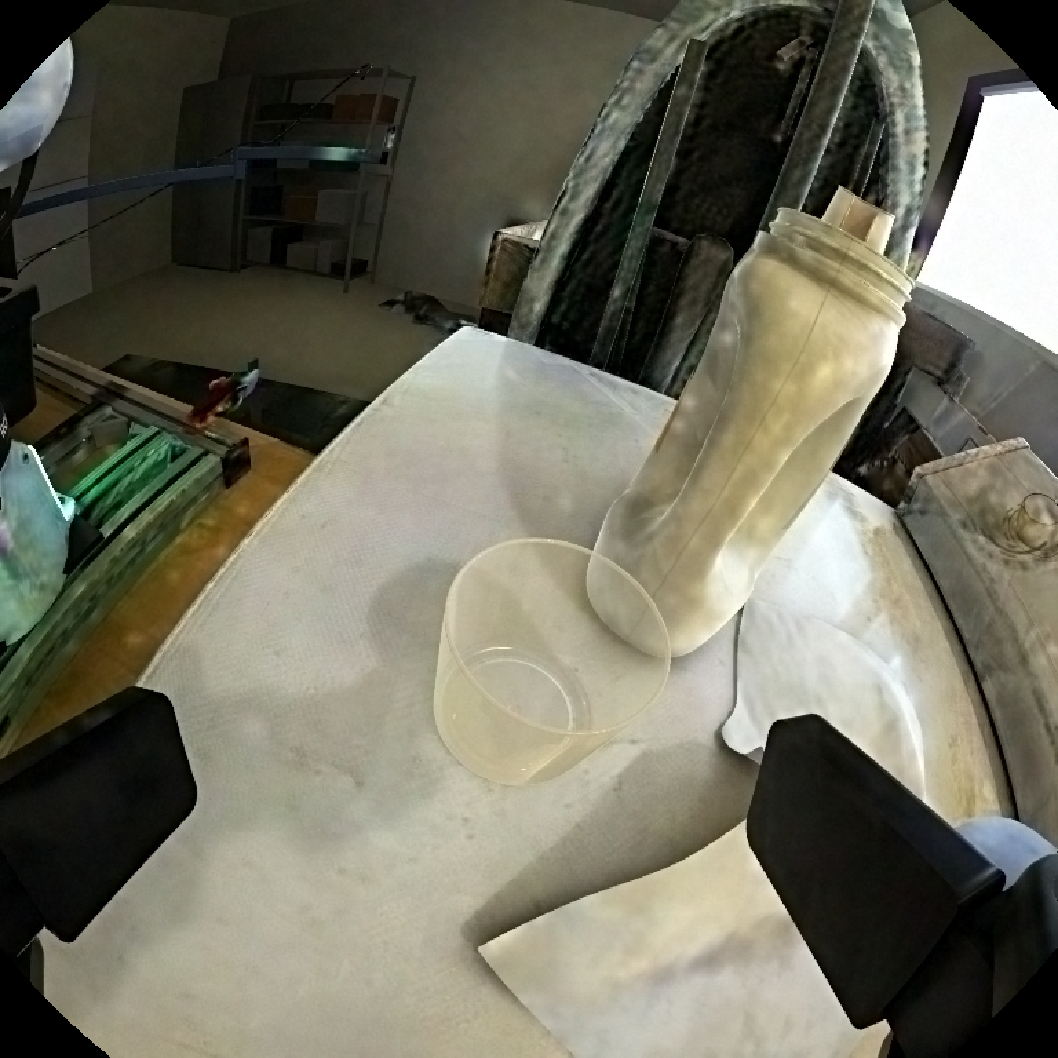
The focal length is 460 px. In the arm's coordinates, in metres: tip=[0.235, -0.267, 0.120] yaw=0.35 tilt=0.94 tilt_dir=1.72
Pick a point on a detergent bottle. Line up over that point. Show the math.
Detergent bottle: pixel (769, 350)
Spot straight below the gripper: (421, 828)
Offset right in the picture ~ 0.076 m
Offset up in the picture ~ 0.104 m
Picture right, in the arm's axes = (cos(yaw), sin(yaw)) = (cos(0.35), sin(0.35)) = (0.939, 0.343)
Picture up, in the arm's axes = (-sin(yaw), cos(yaw)) = (-0.343, 0.939)
Move = offset right * picture right + offset up * picture up = 0.076 * (0.939, 0.343) + 0.104 * (-0.343, 0.939) = (0.036, 0.124) m
New position = tip + move = (0.235, -0.267) + (0.036, 0.124) = (0.271, -0.143) m
Length of the move = sqrt(0.036**2 + 0.124**2) = 0.129 m
Lined up before the move (within 0.02 m)? 0.129 >= 0.02, so no
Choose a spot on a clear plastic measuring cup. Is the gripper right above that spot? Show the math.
Clear plastic measuring cup: pixel (536, 638)
Spot straight below the gripper: (421, 828)
Offset right in the picture ~ 0.036 m
Offset up in the picture ~ 0.077 m
Picture right, in the arm's axes = (cos(yaw), sin(yaw)) = (cos(0.35), sin(0.35)) = (0.939, 0.343)
Picture up, in the arm's axes = (-sin(yaw), cos(yaw)) = (-0.343, 0.939)
Move = offset right * picture right + offset up * picture up = 0.036 * (0.939, 0.343) + 0.077 * (-0.343, 0.939) = (0.007, 0.085) m
New position = tip + move = (0.235, -0.267) + (0.007, 0.085) = (0.242, -0.182) m
Length of the move = sqrt(0.007**2 + 0.085**2) = 0.085 m
Lined up (within 0.02 m)? 0.085 >= 0.02, so no
